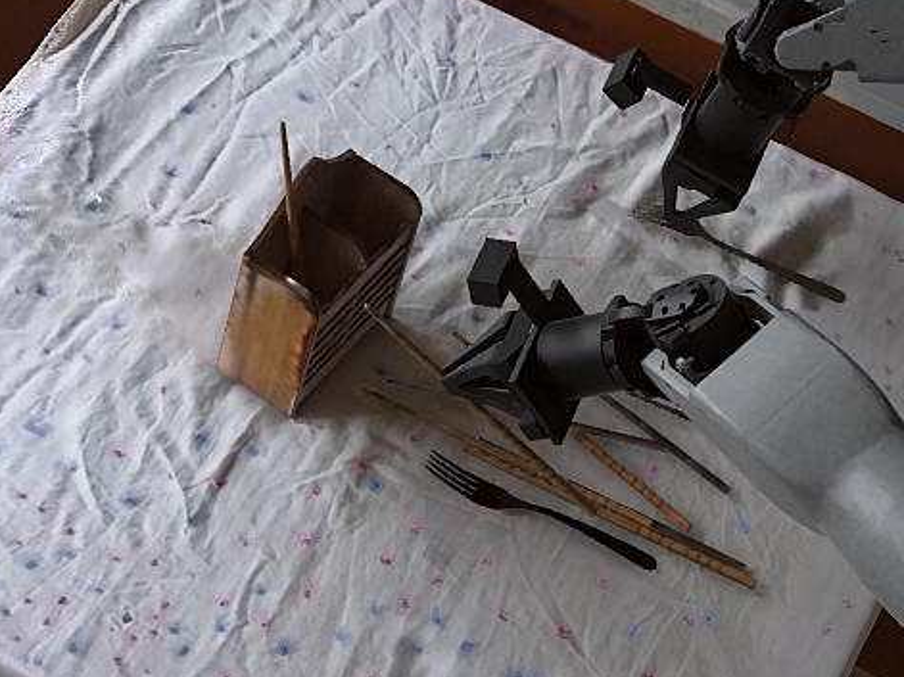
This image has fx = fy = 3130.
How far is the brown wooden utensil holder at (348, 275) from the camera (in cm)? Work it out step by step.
True span ~ 19.9 cm
Edge pixels: (246, 389), (390, 174)
Apparent span = sqrt((390 - 246)**2 + (389 - 174)**2) = 259 px
Distance = focal length * true span / apparent span = 3130 * 19.9 / 259 = 240.5 cm
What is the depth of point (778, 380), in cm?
204.0
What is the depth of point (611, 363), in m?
2.14
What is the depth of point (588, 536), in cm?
235.9
